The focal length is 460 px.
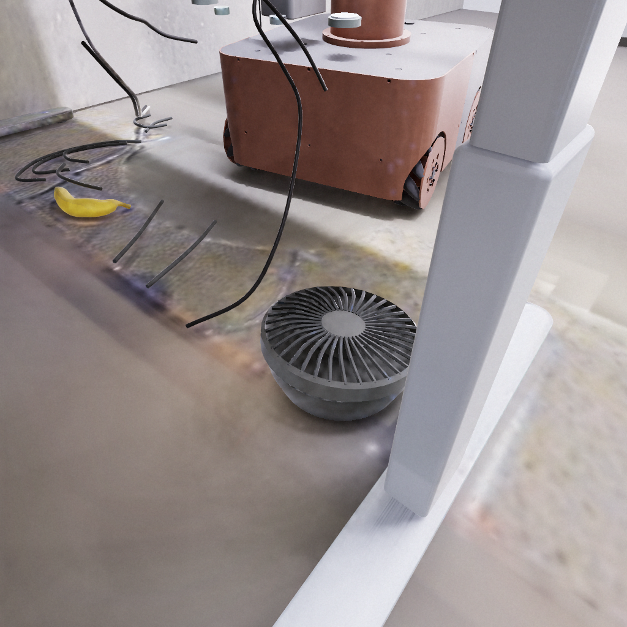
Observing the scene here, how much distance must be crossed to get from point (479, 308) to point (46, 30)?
1539 mm

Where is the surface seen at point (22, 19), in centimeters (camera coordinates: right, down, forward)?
(-78.5, -79.3, 122.9)

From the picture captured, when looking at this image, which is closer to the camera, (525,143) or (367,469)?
(525,143)

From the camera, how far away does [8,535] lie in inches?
18.38

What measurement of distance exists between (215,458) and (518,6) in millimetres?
496

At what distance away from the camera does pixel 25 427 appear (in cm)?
56.4

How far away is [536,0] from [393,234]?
28.31 inches

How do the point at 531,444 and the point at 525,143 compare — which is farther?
the point at 531,444

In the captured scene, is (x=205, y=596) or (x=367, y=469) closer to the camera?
(x=205, y=596)

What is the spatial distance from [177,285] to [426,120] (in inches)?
20.54

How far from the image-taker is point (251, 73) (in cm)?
87.8

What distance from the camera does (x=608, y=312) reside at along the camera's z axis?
2.374ft

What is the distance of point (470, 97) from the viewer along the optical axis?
101.9 cm

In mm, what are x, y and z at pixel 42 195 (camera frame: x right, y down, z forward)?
(-605, -263, 1016)

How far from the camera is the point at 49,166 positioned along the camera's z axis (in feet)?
3.711

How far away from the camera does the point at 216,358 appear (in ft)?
2.132

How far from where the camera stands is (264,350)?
553mm
